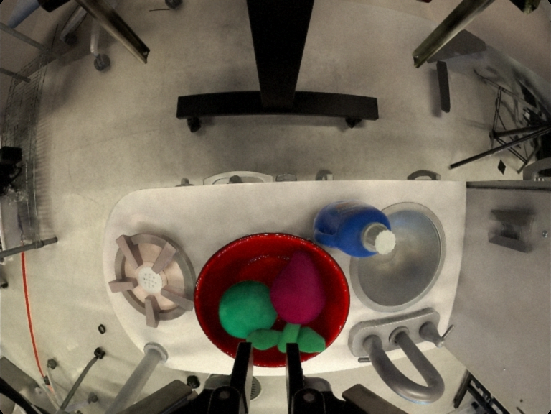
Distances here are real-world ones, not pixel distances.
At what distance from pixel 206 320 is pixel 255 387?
841mm

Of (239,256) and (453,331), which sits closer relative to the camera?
(239,256)

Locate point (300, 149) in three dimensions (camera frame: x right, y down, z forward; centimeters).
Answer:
(7.6, -17.8, 70.7)

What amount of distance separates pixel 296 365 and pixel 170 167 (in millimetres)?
742

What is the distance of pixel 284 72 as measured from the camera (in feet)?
1.312

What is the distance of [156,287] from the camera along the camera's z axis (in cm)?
28.2

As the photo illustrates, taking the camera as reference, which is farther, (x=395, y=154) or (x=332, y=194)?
(x=395, y=154)

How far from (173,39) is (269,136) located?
55.1 centimetres

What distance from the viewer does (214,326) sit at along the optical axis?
23.1 cm

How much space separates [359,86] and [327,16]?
0.316 m

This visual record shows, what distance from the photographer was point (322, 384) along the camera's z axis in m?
0.082

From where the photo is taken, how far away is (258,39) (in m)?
0.289

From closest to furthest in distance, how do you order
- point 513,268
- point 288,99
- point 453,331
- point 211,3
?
point 513,268 < point 453,331 < point 288,99 < point 211,3

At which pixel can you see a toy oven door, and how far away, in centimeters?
(222,175), 39.7 centimeters

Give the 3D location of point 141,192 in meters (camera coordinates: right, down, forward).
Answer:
(-0.182, -0.020, 0.285)

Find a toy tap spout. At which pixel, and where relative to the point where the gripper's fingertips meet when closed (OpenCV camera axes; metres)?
[384, 371], offset (0.113, 0.080, 0.062)

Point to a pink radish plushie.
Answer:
[297,306]

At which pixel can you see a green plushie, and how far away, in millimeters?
[242, 318], 211 millimeters

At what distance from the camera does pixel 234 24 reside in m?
0.668

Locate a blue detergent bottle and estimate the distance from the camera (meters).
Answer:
(350,225), 0.190 meters

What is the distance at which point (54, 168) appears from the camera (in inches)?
27.98

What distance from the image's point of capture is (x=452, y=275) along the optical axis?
0.298m

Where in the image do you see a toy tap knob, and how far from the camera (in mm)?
(428, 330), 266 mm
